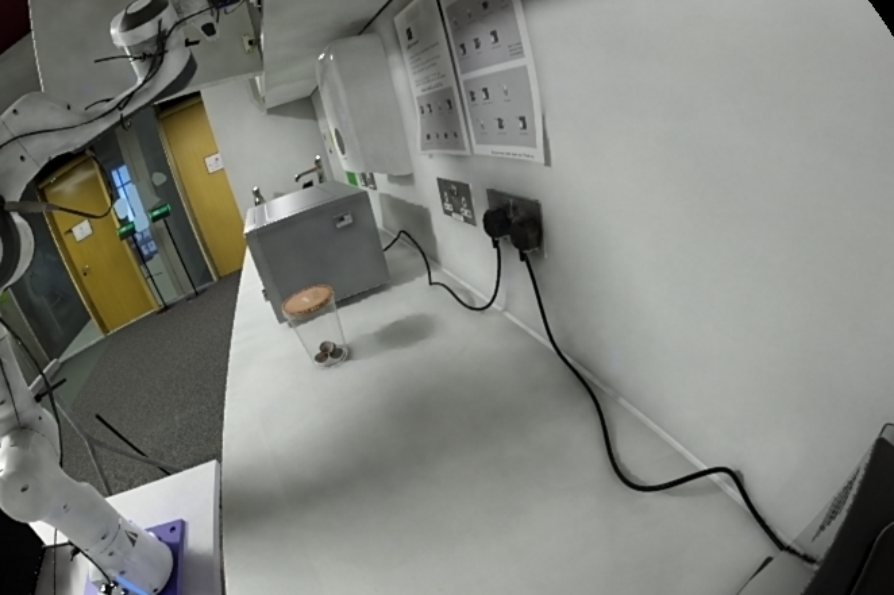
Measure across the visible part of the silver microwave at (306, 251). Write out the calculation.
Actual size ~ 29.3 cm
Opposite edges: (256, 268), (377, 228)
Size in the image = sqrt((377 - 256)**2 + (268 - 228)**2) = 127 px
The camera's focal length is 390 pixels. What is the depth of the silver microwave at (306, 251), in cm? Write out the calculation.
Distance = focal length * actual size / size in the image = 390 * 29.3 / 127 = 90.0 cm
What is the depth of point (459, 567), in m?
0.35
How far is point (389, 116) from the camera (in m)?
0.80
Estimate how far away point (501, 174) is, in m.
0.55
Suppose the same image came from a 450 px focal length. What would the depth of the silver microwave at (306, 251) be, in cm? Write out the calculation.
Distance = focal length * actual size / size in the image = 450 * 29.3 / 127 = 103.8 cm
